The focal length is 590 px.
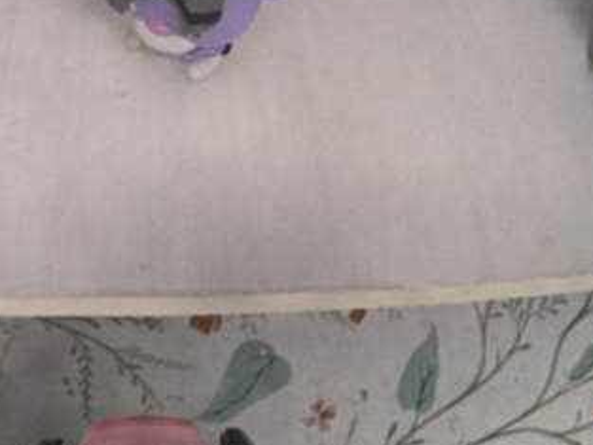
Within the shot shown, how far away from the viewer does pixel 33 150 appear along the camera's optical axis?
128 millimetres

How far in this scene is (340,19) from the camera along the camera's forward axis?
169 millimetres

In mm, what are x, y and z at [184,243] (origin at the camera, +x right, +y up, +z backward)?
(-24, -5, -127)

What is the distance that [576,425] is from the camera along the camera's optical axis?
0.204 m

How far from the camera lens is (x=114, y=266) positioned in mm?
121

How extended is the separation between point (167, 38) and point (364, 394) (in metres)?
0.127

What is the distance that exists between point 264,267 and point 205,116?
41mm

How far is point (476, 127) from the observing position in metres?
0.162

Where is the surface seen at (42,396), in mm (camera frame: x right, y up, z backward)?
(-76, -55, -164)

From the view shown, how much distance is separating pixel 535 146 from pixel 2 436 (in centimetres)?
18.0

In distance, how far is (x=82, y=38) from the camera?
146 millimetres

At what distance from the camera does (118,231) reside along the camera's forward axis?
12.5cm

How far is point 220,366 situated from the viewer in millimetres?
182

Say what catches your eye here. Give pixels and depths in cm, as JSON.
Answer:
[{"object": "purple plastic toy", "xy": [192, 10], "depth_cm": 11.4}]

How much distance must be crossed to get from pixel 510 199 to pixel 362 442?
0.088 meters
